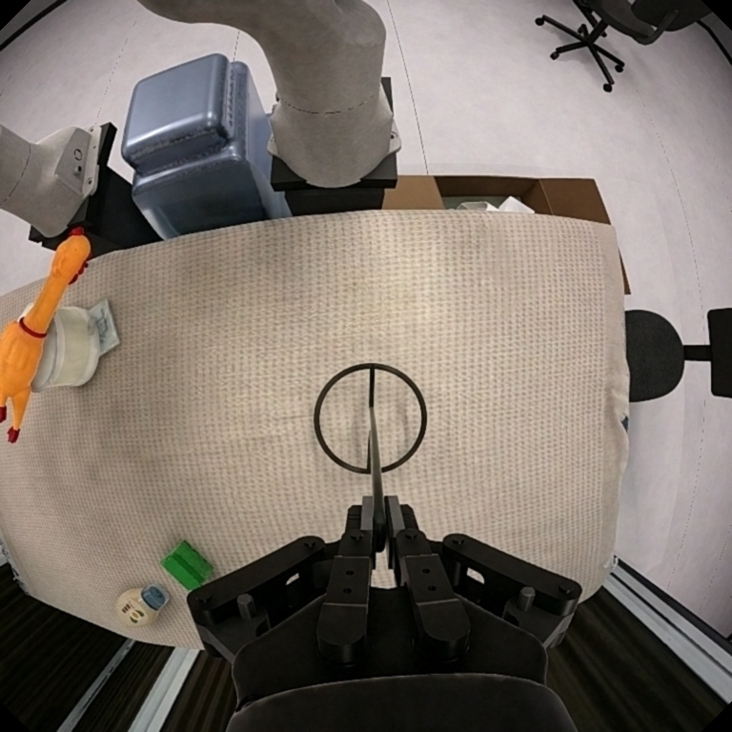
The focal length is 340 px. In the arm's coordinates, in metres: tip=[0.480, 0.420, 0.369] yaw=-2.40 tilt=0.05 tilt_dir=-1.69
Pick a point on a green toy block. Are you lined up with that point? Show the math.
Green toy block: at (199, 569)
Spot straight below the gripper: (362, 416)
Error right in the image ≈ -0.251 m
Error up in the image ≈ -0.241 m
Image right, in the arm's axes = (cos(yaw), sin(yaw)) = (cos(-2.40), sin(-2.40)) = (-0.737, -0.675)
Image up, in the arm's axes = (-sin(yaw), cos(yaw)) = (0.675, -0.737)
Move = error right · image right + error up · image up = -0.251 · (-0.737, -0.675) + (-0.241) · (0.675, -0.737) = (0.022, 0.347) m
Goal = tip + move = (0.480, 0.420) + (0.022, 0.347) = (0.502, 0.767) m
Distance to move = √(0.022² + 0.347²) = 0.348 m
Lined up (within 0.02 m)? 0.348 ≥ 0.02, so no
